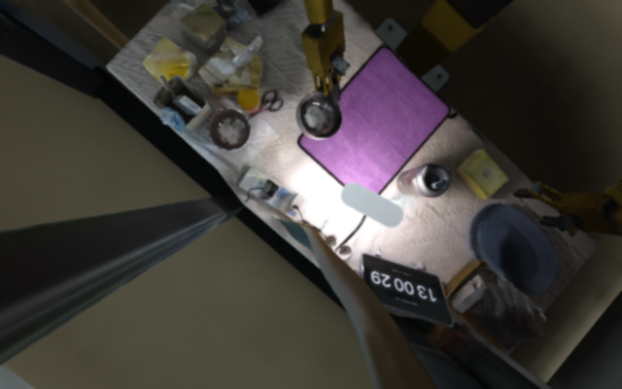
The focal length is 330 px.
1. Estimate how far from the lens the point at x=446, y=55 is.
Approx. 113.8 cm
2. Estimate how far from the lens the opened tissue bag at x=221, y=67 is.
Approx. 86.2 cm
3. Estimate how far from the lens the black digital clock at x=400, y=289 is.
Approx. 88.7 cm
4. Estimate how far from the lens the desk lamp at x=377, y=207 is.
Approx. 72.5 cm
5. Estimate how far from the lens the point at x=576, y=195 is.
Approx. 71.0 cm
